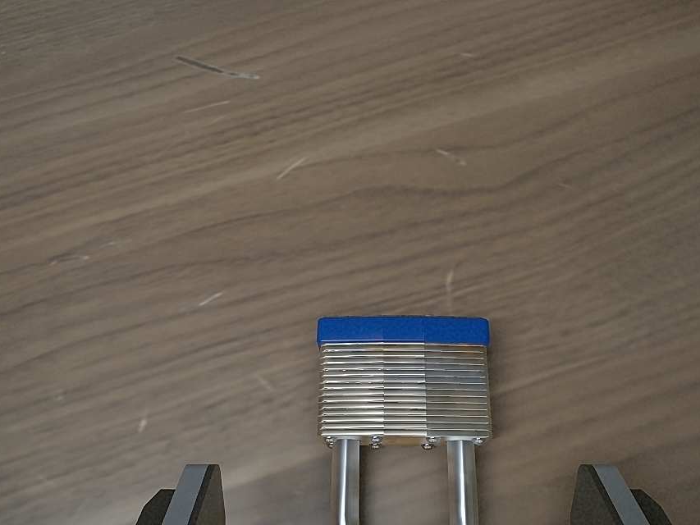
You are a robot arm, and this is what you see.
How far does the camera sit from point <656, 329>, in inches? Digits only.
8.0
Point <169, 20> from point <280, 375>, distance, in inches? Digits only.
6.7
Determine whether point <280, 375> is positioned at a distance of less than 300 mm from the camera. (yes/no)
Yes
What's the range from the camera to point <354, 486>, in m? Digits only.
0.172
